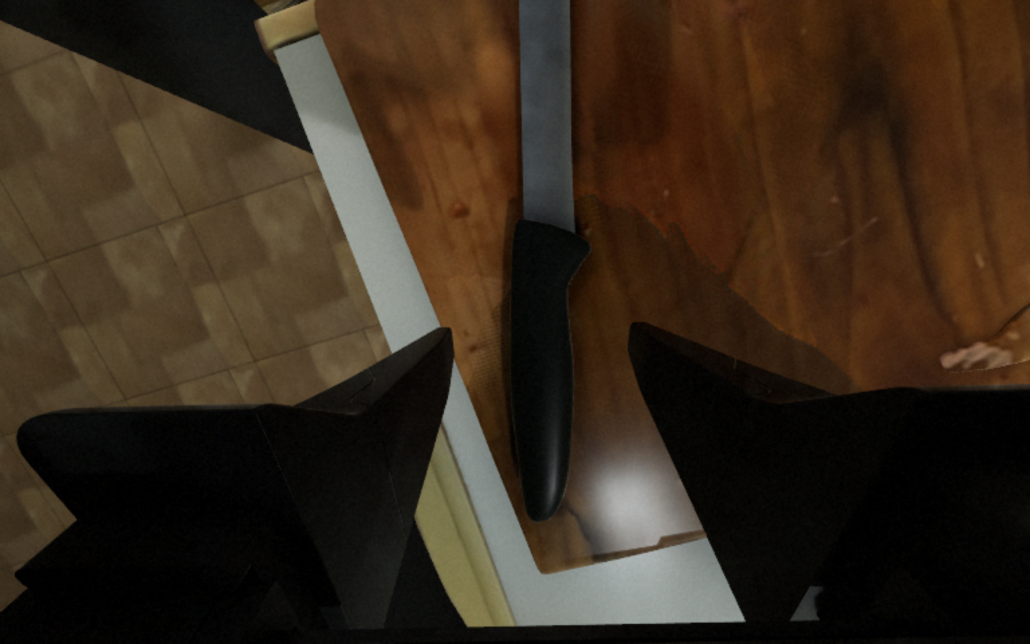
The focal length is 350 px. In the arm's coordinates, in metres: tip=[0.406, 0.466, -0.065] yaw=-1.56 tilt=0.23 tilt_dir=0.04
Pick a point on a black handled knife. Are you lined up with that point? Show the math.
Black handled knife: pixel (542, 482)
Going straight down, the gripper lands at: (535, 318)
Error right in the picture ≈ 0.002 m
Error up in the picture ≈ -0.075 m
Picture right, in the arm's axes = (cos(yaw), sin(yaw)) = (cos(-1.56), sin(-1.56)) = (0.011, -1.000)
Picture up, in the arm's axes = (-sin(yaw), cos(yaw)) = (1.000, 0.011)
Move = error right × picture right + error up × picture up = 0.002 × (0.011, -1.000) + (-0.075) × (1.000, 0.011) = (-0.075, -0.003) m
New position = tip + move = (0.406, 0.466) + (-0.075, -0.003) = (0.331, 0.463) m
Distance to move = √((-0.075)² + (-0.003)²) = 0.075 m
Lined up (within 0.02 m)? 0.075 ≥ 0.02, so no
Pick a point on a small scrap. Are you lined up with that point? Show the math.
Small scrap: pixel (1018, 336)
Going straight down, the gripper lands at: (535, 318)
Error right in the picture ≈ 0.215 m
Error up in the picture ≈ -0.016 m
Picture right, in the arm's axes = (cos(yaw), sin(yaw)) = (cos(-1.56), sin(-1.56)) = (0.011, -1.000)
Picture up, in the arm's axes = (-sin(yaw), cos(yaw)) = (1.000, 0.011)
Move = error right × picture right + error up × picture up = 0.215 × (0.011, -1.000) + (-0.016) × (1.000, 0.011) = (-0.014, -0.215) m
New position = tip + move = (0.406, 0.466) + (-0.014, -0.215) = (0.392, 0.251) m
Distance to move = √((-0.014)² + (-0.215)²) = 0.215 m
Lined up (within 0.02 m)? 0.215 ≥ 0.02, so no
